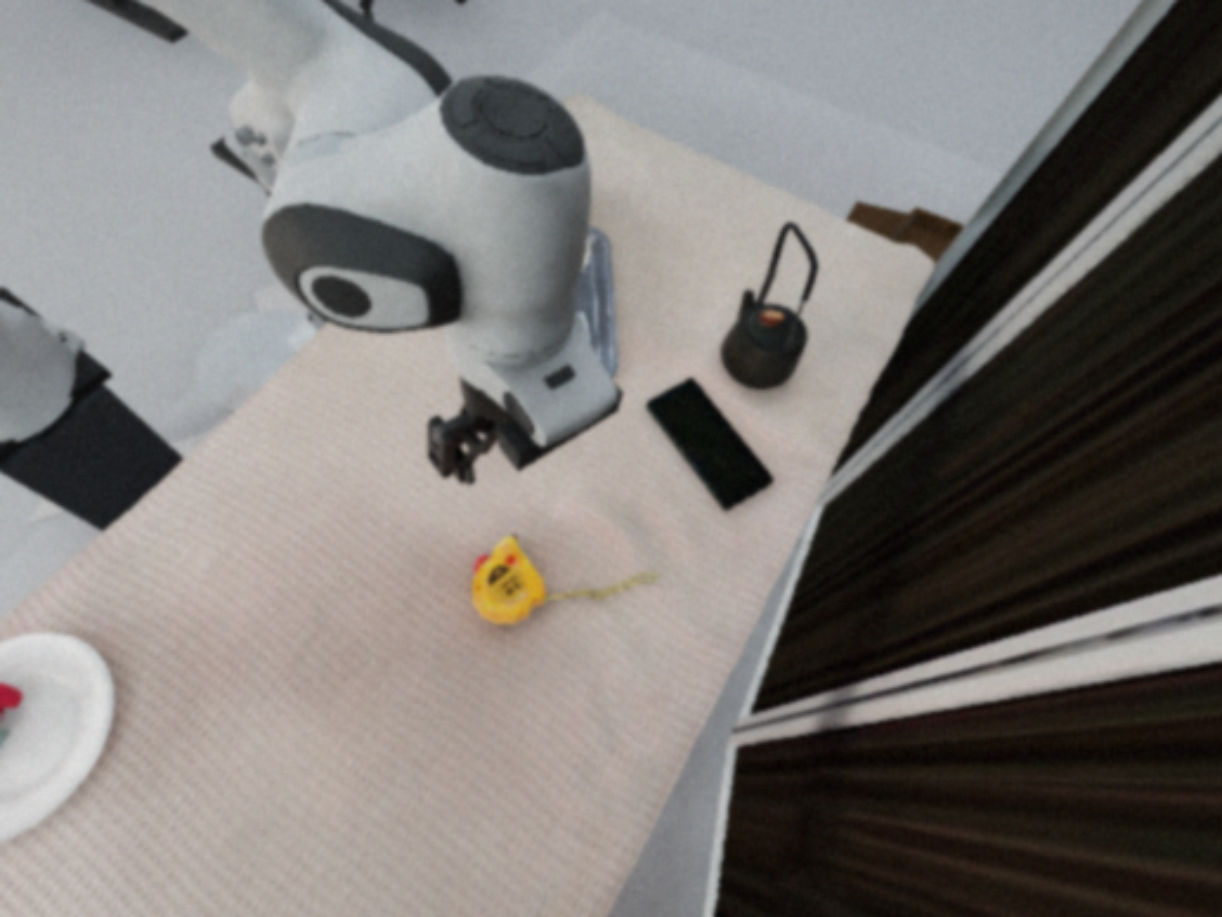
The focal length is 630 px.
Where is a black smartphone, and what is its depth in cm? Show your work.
Location: (691, 421)
Edge pixels: (668, 390), (751, 498)
Size in the image = sqrt((751 - 668)^2 + (498 - 390)^2) = 136 px
True size: about 16.0 cm
Distance = focal length * true size / size in the image = 630 * 16.0 / 136 = 74.1 cm
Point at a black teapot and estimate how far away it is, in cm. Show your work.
Location: (743, 367)
Edge pixels: (745, 387), (808, 241)
Size in the image = sqrt((808 - 745)^2 + (387 - 241)^2) = 159 px
True size: about 18.0 cm
Distance = focal length * true size / size in the image = 630 * 18.0 / 159 = 71.3 cm
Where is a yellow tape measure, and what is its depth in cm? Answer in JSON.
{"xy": [499, 580], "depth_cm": 62.7}
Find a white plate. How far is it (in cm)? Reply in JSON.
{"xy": [74, 710], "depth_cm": 58.9}
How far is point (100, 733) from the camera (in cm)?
56.5
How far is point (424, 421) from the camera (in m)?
0.738
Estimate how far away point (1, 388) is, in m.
0.659
